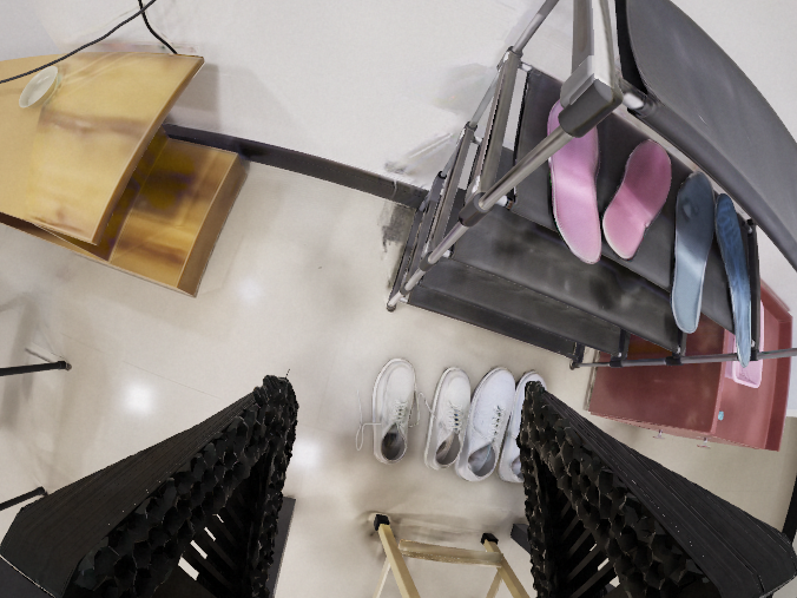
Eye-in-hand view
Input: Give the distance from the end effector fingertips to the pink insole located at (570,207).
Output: 33.1 centimetres
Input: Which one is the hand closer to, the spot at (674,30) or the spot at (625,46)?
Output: The spot at (625,46)
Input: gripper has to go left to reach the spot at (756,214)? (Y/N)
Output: N
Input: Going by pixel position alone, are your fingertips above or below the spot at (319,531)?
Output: Above
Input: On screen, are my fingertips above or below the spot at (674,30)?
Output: Below
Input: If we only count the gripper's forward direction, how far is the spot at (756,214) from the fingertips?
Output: 14.5 centimetres
